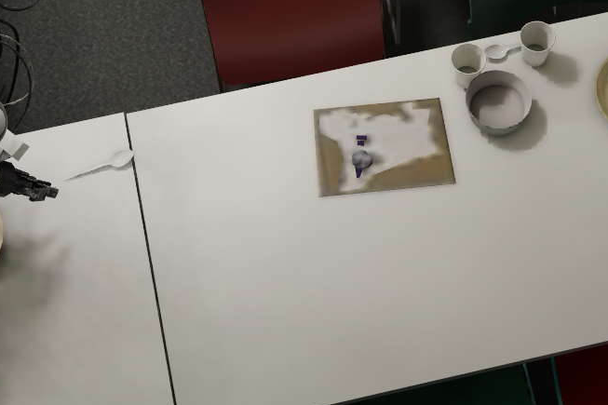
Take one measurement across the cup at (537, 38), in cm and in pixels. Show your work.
Actual span ≈ 10.3 cm
Edges: (537, 21), (537, 65)
Span in pixels = 65 − 21 = 44 px
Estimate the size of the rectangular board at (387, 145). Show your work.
Actual span ≈ 29.1 cm
Edges: (315, 153), (447, 140)
Span in pixels = √((447 − 315)² + (153 − 140)²) = 133 px
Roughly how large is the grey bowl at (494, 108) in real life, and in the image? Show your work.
Actual span ≈ 14.3 cm
Edges: (465, 102), (531, 102)
Span in pixels = 531 − 465 = 66 px
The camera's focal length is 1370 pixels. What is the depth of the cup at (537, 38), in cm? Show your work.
Distance = focal length × actual span ÷ span in pixels = 1370 × 10.3 ÷ 44 = 320.7 cm
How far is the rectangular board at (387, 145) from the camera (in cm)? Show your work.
Distance = focal length × actual span ÷ span in pixels = 1370 × 29.1 ÷ 133 = 299.8 cm
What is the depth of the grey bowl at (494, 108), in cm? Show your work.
Distance = focal length × actual span ÷ span in pixels = 1370 × 14.3 ÷ 66 = 296.8 cm
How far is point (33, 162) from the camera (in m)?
3.02
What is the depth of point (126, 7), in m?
4.04
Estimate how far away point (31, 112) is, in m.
3.90
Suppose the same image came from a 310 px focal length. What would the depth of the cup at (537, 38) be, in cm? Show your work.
Distance = focal length × actual span ÷ span in pixels = 310 × 10.3 ÷ 44 = 72.6 cm
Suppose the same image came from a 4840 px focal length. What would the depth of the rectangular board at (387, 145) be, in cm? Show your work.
Distance = focal length × actual span ÷ span in pixels = 4840 × 29.1 ÷ 133 = 1059.0 cm
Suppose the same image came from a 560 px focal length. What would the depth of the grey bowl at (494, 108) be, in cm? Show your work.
Distance = focal length × actual span ÷ span in pixels = 560 × 14.3 ÷ 66 = 121.3 cm
